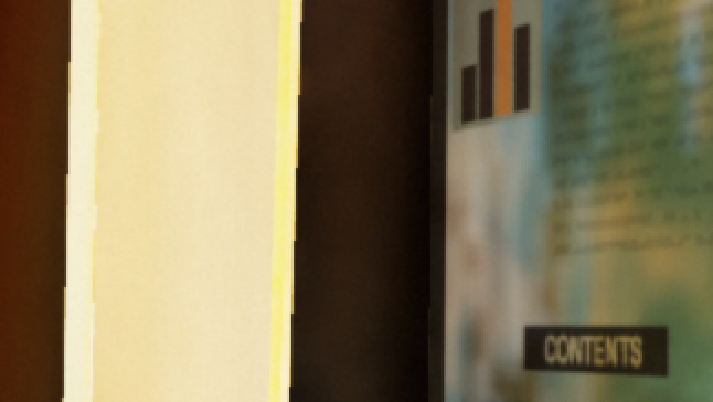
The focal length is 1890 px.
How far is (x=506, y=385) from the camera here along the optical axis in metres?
0.284

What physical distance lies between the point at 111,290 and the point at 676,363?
0.181 m

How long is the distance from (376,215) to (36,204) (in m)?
0.131

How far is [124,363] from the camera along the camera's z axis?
2.64 inches

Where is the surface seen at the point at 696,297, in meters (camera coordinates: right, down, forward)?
(0.043, 0.012, 0.237)

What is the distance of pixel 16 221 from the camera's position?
0.183 m

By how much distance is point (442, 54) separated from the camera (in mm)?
309

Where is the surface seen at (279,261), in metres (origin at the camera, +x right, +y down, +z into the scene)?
(-0.003, 0.002, 0.066)

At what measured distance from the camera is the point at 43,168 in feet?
0.621

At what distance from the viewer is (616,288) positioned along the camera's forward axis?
255 mm

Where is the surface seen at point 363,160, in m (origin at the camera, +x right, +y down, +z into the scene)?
(0.001, -0.007, 0.314)

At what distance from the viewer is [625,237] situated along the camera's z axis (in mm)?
253

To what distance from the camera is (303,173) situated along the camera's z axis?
1.029 feet

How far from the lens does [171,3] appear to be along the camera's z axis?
0.066 metres
